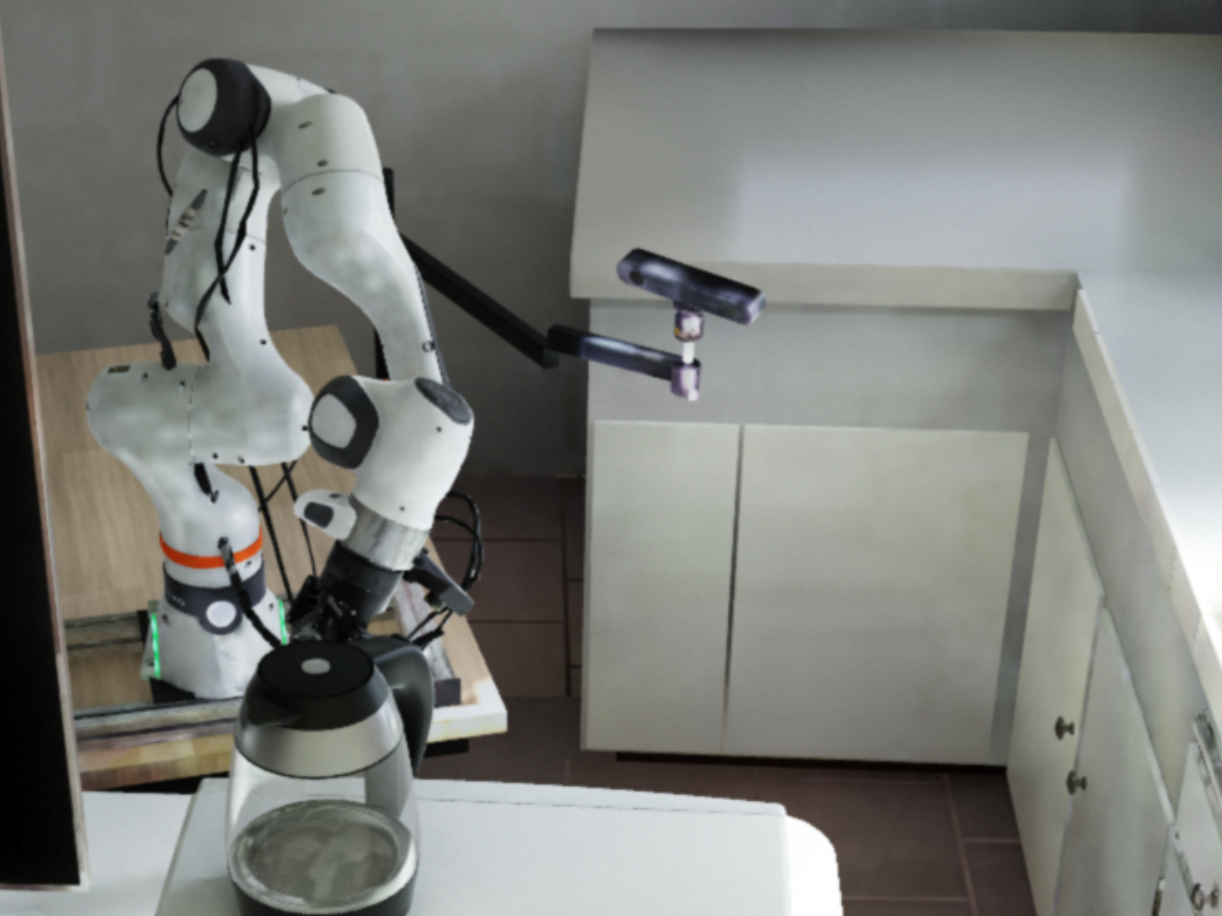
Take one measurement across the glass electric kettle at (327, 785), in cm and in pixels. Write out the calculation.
Actual size ≈ 15.0 cm
Endpoints: (229, 776), (415, 794)
Apparent size = sqrt((415 - 229)^2 + (794 - 776)^2) = 187 px
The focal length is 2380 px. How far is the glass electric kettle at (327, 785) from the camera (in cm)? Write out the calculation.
Distance from the camera = focal length * actual size / apparent size = 2380 * 15.0 / 187 = 190.9 cm
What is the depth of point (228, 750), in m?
2.73
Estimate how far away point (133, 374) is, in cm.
260.1
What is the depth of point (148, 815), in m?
2.62
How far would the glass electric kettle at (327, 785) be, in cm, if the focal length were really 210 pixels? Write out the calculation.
Distance from the camera = focal length * actual size / apparent size = 210 * 15.0 / 187 = 16.8 cm
